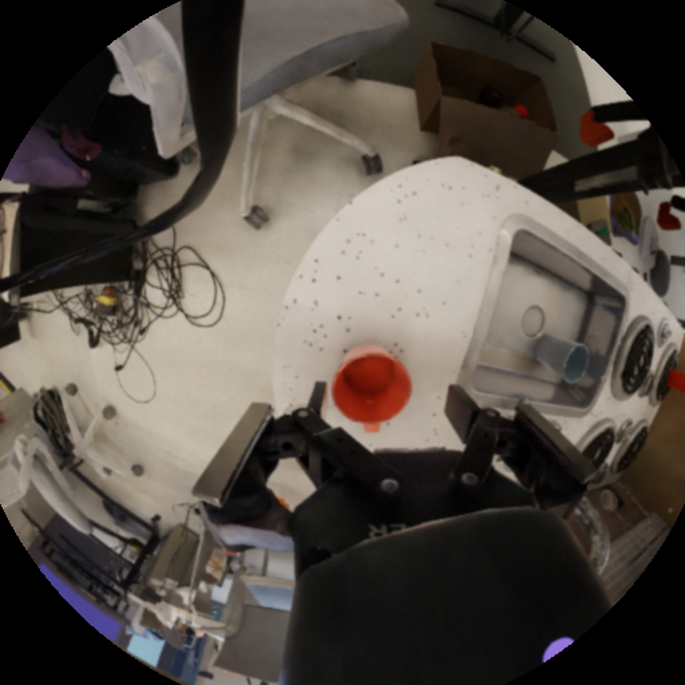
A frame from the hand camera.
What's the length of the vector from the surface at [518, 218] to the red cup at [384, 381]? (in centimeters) 19.1 cm
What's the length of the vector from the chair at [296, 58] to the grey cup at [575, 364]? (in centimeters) 52.0 cm
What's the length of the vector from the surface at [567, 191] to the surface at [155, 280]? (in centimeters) 121.0 cm
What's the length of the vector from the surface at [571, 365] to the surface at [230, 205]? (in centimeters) 89.2 cm
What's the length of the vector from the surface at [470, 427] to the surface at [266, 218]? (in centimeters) 71.3 cm
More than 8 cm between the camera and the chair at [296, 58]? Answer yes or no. yes
